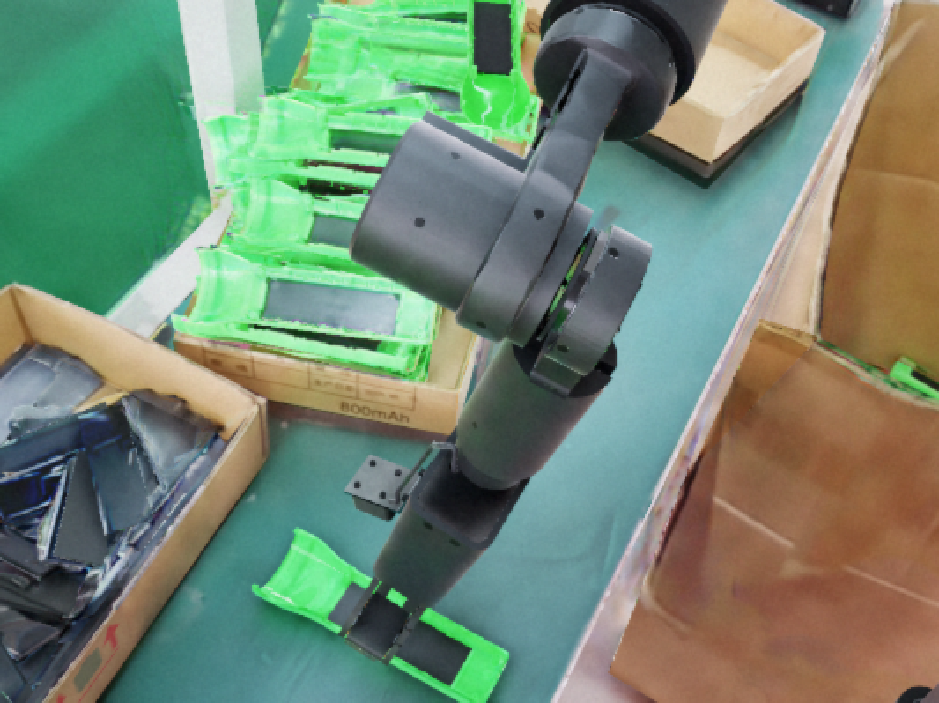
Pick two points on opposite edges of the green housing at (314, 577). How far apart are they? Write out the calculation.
Physical span ~ 4.9 cm
Opposite edges: (294, 611), (332, 550)
Span in pixels = sqrt((332 - 294)**2 + (611 - 550)**2) = 72 px
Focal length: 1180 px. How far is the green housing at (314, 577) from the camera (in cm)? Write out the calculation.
Distance from the camera = focal length * physical span / span in pixels = 1180 * 4.9 / 72 = 80.3 cm
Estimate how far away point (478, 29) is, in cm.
94.7
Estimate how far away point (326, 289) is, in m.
0.812
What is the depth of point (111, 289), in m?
0.941
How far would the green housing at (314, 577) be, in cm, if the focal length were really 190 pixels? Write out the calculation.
Distance from the camera = focal length * physical span / span in pixels = 190 * 4.9 / 72 = 12.9 cm
